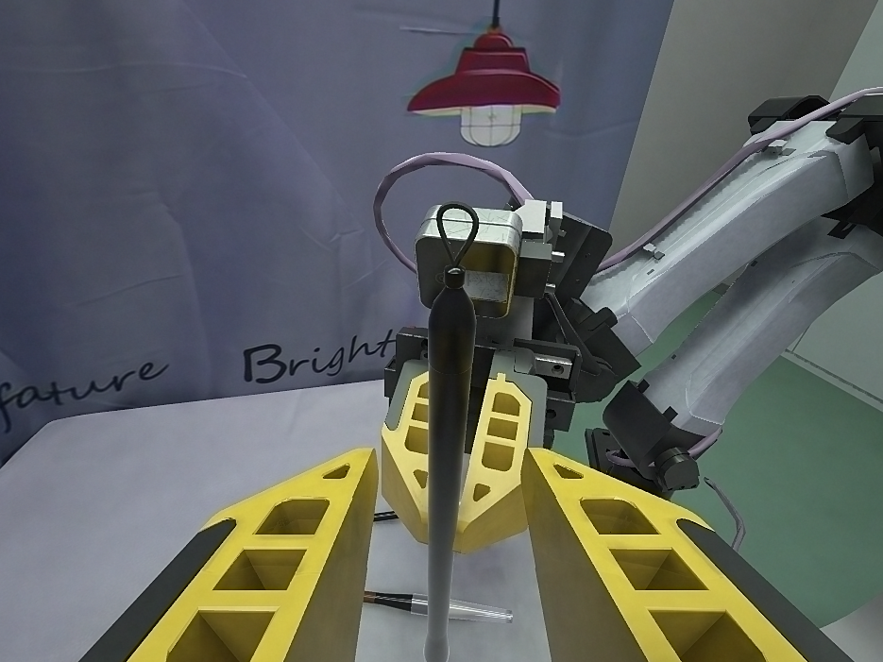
How far in the gripper's pointing direction does the point at (x=415, y=546) lie beyond the fingertips, in centimetres?
about 13.0 centimetres
Work out how much the end effector should move sideways and vertically to point at the point at (x=415, y=546). Answer in centimetres.
left by 2.7 centimetres, down by 31.1 centimetres
offset fingertips→the point at (x=490, y=171), gripper frame, all three axes
Answer in centimetres.
right by 2.6 centimetres, up by 5.2 centimetres, forward by 14.5 centimetres
Does reaching the point at (x=525, y=334) mean moving the hand left or right?
right
Project the fingertip-to-point at (x=525, y=334) vector onto the approach axis: how long is it, in centimetres?
about 9.3 centimetres
